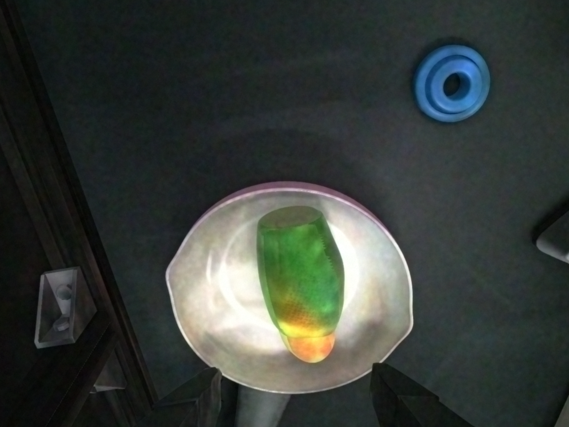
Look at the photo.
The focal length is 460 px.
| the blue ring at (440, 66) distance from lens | 0.20 m |
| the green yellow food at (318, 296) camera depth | 0.21 m |
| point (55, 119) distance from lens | 0.22 m |
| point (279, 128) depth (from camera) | 0.22 m |
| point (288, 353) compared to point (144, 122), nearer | point (144, 122) |
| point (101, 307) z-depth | 0.24 m |
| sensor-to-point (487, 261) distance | 0.25 m |
